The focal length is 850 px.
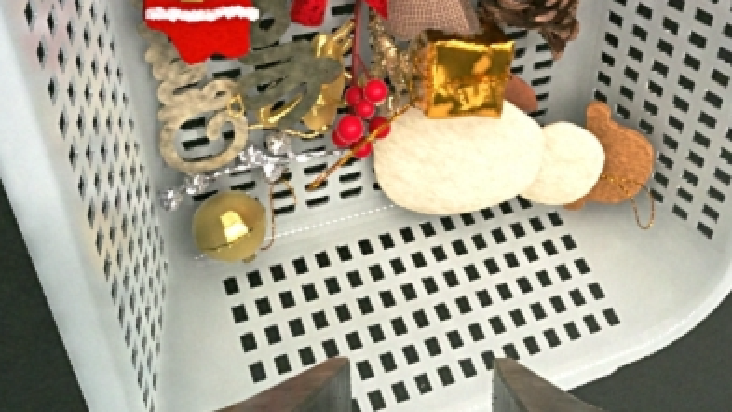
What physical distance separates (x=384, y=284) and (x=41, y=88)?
20.8 cm

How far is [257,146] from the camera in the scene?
35.1cm

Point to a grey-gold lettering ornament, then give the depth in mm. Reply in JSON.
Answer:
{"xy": [176, 118], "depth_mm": 330}

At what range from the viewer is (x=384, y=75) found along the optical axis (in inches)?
13.60

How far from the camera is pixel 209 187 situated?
364 mm

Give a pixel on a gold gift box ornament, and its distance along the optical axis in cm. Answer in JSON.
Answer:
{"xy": [444, 60], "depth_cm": 32.1}

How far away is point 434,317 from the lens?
0.378 meters

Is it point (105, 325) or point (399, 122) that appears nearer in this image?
point (105, 325)

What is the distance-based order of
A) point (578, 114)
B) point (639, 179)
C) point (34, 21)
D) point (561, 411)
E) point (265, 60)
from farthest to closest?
point (578, 114) > point (639, 179) > point (265, 60) > point (34, 21) > point (561, 411)

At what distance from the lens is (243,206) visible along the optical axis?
1.151ft

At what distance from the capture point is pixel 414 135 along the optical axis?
366mm

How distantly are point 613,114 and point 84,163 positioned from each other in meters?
0.242

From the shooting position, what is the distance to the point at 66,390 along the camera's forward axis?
0.417 meters

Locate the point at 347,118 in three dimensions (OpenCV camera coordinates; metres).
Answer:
(-0.007, -0.033, 0.322)

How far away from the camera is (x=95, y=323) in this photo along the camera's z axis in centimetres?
24.8

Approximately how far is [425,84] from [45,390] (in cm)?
23.0

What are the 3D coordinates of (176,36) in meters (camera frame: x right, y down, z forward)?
(-0.064, -0.058, 0.293)

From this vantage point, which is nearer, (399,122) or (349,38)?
(349,38)

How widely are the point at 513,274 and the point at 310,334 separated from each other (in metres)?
0.097
